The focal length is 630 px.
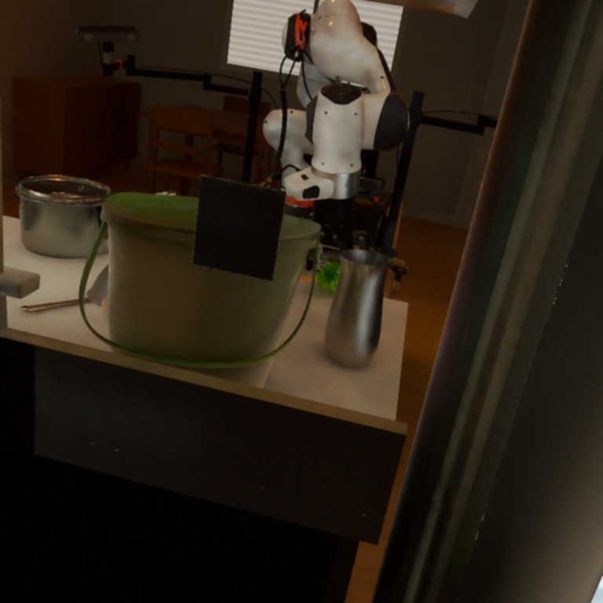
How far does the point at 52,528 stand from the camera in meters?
0.783

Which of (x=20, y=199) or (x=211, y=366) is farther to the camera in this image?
(x=20, y=199)

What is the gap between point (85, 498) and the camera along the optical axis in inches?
29.72

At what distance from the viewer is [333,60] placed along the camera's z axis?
1.247 meters

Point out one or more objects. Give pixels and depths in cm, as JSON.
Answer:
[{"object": "glass pot lid", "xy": [47, 188], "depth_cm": 121.5}, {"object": "tall steel pitcher", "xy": [359, 330], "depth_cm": 92.0}]

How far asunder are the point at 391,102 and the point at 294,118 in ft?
2.038

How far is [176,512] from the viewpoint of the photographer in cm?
73.5

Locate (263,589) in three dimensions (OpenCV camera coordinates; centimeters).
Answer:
(-4.5, 34.0, 75.0)

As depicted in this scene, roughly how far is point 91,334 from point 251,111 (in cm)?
147.7

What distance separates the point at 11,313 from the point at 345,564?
1.975 feet

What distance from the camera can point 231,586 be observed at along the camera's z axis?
29.85 inches

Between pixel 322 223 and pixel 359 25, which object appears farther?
pixel 359 25

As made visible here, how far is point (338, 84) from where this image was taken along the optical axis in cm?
104.8

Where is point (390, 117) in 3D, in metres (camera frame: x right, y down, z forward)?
(0.155, -0.320, 1.102)

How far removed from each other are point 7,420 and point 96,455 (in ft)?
0.351

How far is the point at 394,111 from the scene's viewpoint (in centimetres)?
110.2

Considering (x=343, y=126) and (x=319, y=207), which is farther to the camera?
(x=319, y=207)

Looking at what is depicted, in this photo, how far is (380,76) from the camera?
3.888 feet
